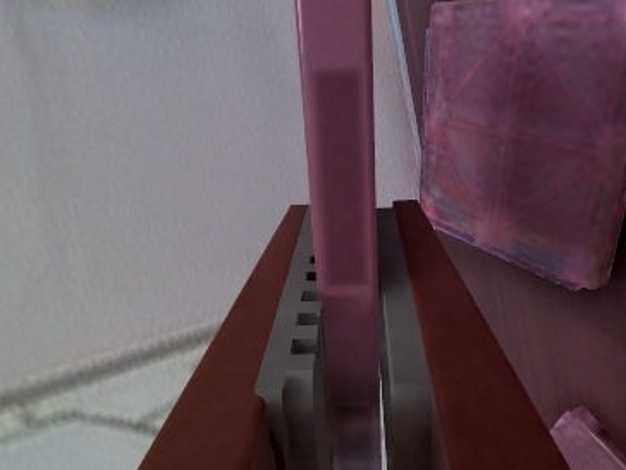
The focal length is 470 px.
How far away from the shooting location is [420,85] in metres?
0.186

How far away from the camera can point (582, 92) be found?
4.49 inches

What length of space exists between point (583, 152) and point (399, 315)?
0.102m

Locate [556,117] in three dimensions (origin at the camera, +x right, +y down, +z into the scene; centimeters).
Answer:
(6.6, -3.2, 12.2)

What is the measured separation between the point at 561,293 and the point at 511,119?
0.194ft

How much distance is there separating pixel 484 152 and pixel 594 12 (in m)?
0.049

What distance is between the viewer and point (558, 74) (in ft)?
0.390

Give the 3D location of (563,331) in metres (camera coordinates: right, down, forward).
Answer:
(0.084, 0.032, 0.149)

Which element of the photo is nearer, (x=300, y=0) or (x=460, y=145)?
(x=300, y=0)

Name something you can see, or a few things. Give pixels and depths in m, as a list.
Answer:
- pink square tile [341,28]: 0.037 m

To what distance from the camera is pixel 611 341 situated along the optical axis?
13.4 centimetres

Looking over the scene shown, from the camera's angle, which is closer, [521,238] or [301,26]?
[301,26]

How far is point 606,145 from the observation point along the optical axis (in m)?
0.111

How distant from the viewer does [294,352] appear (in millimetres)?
39

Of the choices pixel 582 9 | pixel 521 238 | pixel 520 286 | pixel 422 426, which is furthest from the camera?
pixel 520 286

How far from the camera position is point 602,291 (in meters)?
0.133

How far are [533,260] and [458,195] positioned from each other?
0.036 m

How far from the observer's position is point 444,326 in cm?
3.9
